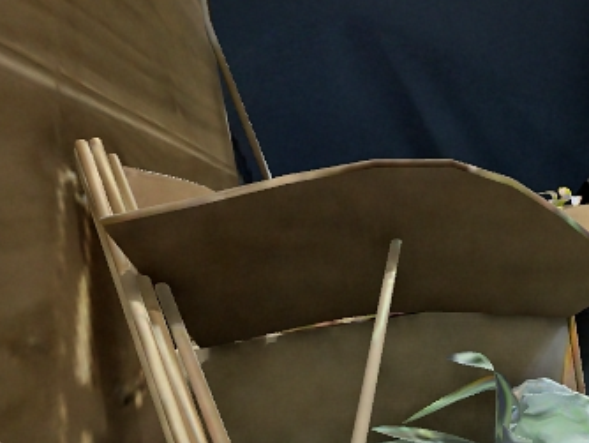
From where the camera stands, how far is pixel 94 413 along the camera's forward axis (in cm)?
18.6

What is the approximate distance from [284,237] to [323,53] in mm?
391

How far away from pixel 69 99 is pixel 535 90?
0.470 metres

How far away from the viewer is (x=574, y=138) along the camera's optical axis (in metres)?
0.515

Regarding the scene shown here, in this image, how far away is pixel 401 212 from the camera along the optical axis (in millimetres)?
153

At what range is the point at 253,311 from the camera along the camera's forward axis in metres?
0.190

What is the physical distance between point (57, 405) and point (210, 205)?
0.264 ft

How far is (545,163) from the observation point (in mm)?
515

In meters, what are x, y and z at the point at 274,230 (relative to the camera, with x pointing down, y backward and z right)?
(0.003, -0.155, -0.005)

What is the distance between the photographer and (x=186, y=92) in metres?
0.380

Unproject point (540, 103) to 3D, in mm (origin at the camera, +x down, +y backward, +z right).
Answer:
(-128, -519, 266)

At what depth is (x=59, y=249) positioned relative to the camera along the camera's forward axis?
185mm

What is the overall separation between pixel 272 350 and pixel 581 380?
12.7 centimetres

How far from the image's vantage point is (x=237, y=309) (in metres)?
0.187

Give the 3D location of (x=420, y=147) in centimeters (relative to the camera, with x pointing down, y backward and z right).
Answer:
(-7.4, -50.2, 12.8)

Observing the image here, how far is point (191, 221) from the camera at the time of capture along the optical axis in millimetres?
148
